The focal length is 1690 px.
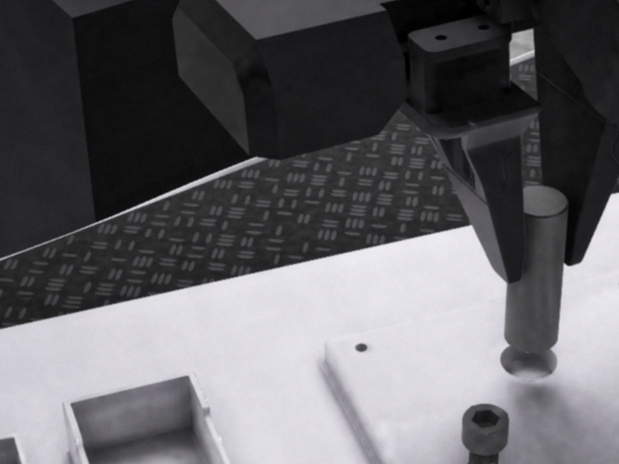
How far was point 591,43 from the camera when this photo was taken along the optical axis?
0.373 meters

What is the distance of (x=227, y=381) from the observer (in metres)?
0.518

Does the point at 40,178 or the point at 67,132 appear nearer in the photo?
the point at 67,132

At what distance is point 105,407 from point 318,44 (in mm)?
146

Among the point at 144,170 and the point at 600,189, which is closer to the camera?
the point at 600,189

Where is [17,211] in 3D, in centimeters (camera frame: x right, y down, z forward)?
(-15.0, -1.1, 88.0)

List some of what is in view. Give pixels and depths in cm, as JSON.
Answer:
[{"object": "small grey bolt", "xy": [477, 424], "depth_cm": 46.7}]

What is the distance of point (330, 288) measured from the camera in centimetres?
55.4

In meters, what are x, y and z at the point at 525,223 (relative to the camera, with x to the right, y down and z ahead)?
(0.060, -0.002, 0.468)

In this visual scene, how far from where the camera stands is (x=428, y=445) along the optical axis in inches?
18.96

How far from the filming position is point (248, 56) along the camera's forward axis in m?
0.390

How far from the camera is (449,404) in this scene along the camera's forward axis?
0.495 metres

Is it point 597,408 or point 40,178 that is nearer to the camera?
point 597,408

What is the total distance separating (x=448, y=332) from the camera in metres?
0.522

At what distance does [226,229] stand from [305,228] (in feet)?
0.090

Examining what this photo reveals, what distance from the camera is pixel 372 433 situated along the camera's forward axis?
1.598 ft

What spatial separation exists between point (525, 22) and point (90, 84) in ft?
1.156

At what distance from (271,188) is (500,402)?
0.152 meters
